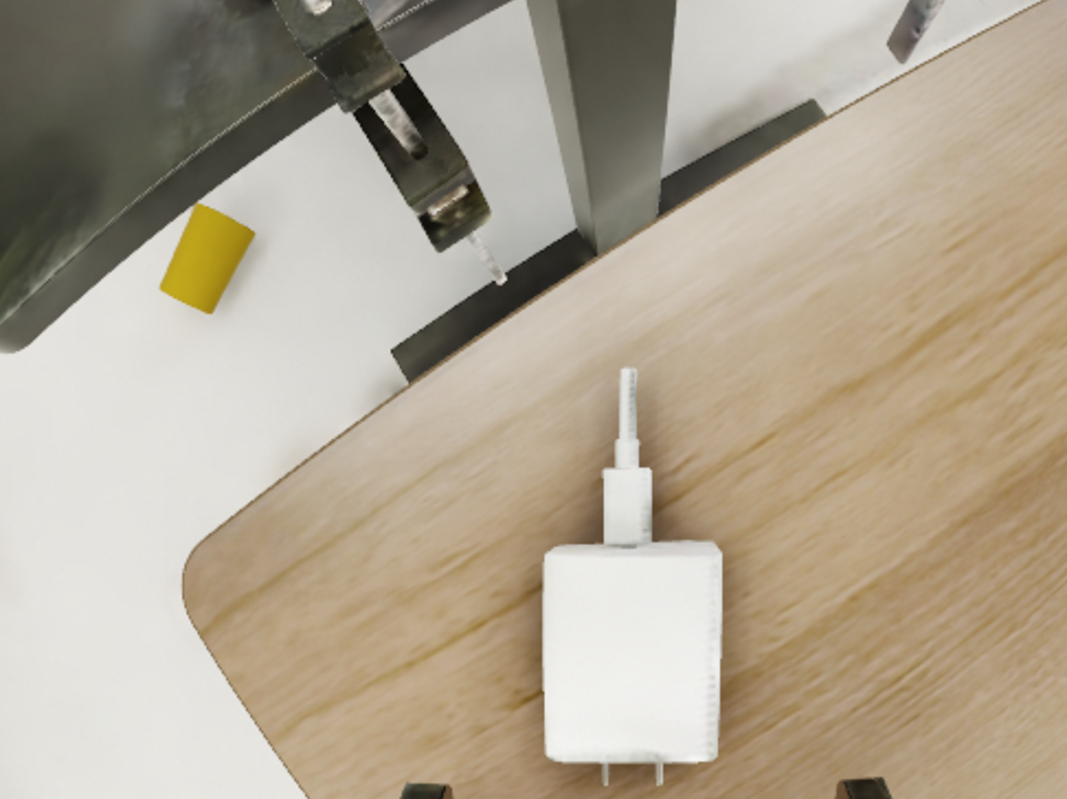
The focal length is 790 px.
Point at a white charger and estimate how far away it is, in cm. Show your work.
Position in the image: (653, 674)
Edge pixels: (633, 368), (633, 761)
Size in pixels = 761 − 368 = 393 px
Actual size ≈ 8.8 cm
Depth = focal length × actual size ÷ size in pixels = 790 × 8.8 ÷ 393 = 17.7 cm
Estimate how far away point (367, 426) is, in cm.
19.1
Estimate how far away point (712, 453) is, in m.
0.191
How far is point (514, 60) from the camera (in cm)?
91.7
